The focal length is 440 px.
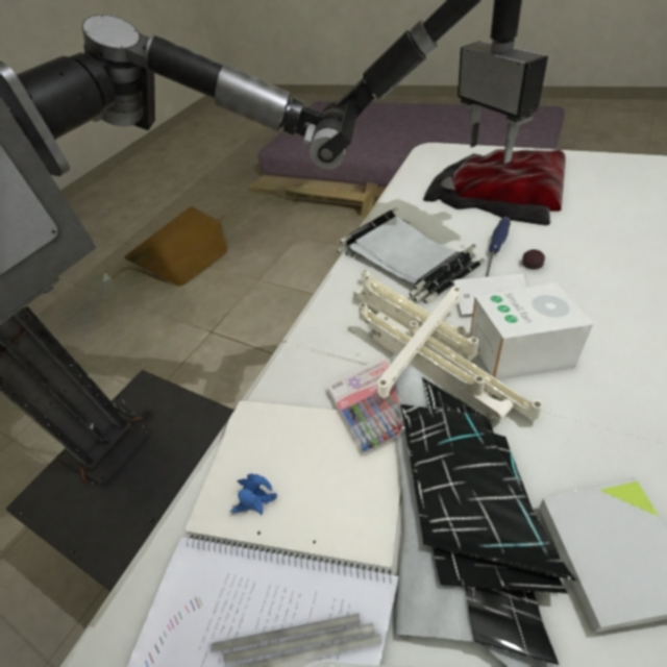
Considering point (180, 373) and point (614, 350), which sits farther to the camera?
point (180, 373)

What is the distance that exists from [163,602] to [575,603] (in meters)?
0.504

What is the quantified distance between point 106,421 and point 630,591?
3.887 feet

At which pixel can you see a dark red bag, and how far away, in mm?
(529, 181), 1074 mm

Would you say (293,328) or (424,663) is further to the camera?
(293,328)

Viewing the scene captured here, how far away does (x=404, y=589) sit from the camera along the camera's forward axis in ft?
1.741

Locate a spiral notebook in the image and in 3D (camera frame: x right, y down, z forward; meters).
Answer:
(310, 504), at (-0.034, 0.247, 0.634)

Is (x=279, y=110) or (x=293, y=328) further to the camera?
(x=293, y=328)

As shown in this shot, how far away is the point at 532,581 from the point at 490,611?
6.0 centimetres

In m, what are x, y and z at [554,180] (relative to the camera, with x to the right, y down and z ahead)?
(0.543, -0.375, 1.078)

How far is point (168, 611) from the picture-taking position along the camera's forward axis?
1.818 feet

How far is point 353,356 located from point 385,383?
136mm

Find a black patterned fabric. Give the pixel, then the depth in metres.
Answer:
(469, 516), 0.564 metres

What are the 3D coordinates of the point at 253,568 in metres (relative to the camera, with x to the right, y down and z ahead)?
(-0.105, 0.309, 0.577)

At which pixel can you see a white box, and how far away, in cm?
[560,330], 66.2 cm

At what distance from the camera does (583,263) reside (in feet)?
2.969

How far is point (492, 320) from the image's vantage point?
27.15 inches

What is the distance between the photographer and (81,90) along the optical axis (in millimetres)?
682

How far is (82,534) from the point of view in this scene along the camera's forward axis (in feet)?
3.518

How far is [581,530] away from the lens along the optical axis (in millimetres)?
536

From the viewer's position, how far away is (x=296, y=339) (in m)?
0.869

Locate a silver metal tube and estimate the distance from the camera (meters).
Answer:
(372, 640), 0.499 meters
